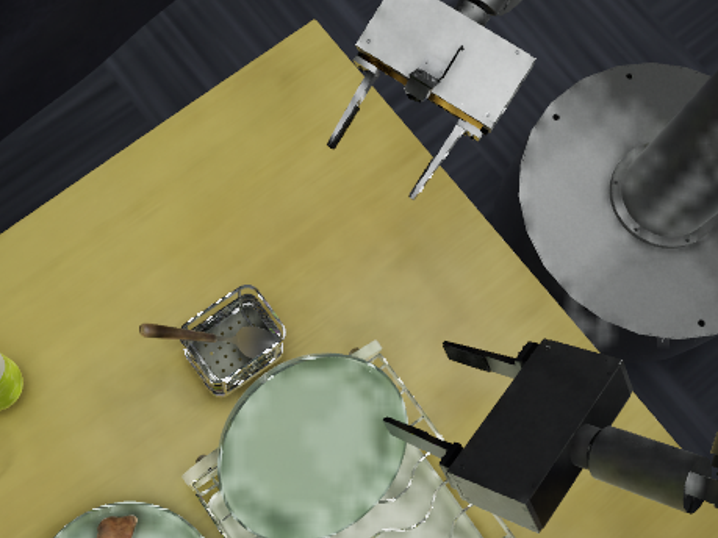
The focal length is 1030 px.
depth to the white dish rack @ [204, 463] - 105.7 centimeters
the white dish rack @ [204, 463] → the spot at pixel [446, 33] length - 50.6 centimeters
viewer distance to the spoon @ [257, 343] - 118.4 centimeters
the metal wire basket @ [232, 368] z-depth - 118.8 centimeters
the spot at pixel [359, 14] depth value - 217.3 centimeters
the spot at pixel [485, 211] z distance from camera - 207.7 centimeters
